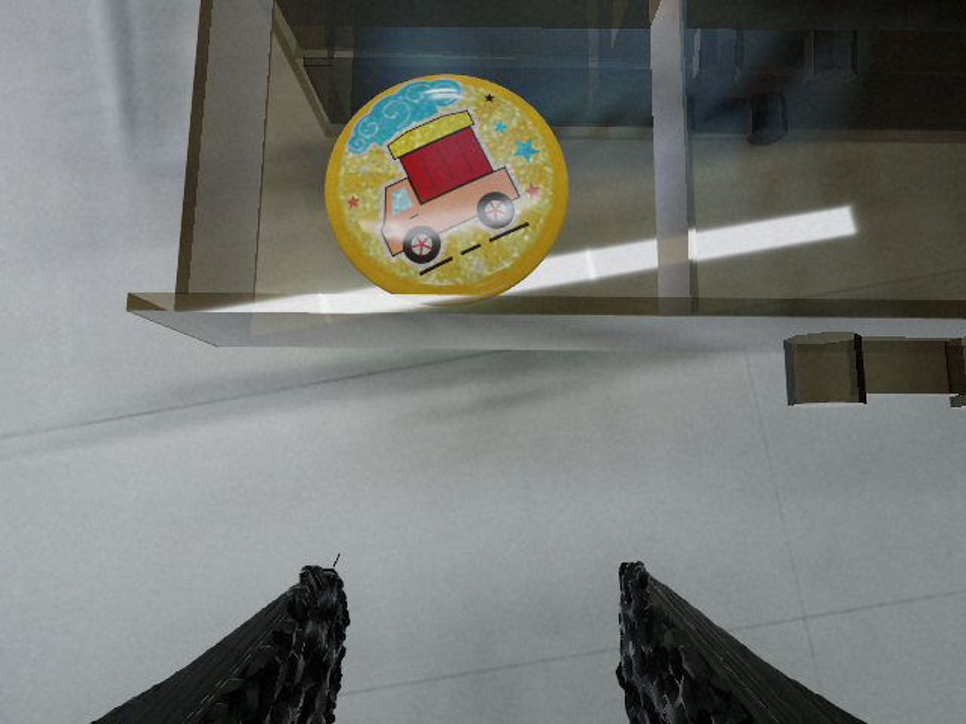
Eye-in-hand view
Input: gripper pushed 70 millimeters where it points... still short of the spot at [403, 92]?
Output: No.
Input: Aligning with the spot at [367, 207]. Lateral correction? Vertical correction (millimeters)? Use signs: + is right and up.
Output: -19, 61
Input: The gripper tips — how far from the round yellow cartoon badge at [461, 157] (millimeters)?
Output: 75
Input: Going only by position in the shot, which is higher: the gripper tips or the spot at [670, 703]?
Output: The gripper tips.
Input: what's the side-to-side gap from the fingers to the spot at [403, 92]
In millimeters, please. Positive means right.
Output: -13
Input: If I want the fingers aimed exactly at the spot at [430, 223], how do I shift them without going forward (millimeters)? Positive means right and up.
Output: -8, 58
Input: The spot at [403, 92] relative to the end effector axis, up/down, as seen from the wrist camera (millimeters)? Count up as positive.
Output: 79
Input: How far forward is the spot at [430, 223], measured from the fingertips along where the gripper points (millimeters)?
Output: 24
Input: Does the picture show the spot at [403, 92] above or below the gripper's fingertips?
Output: Above.
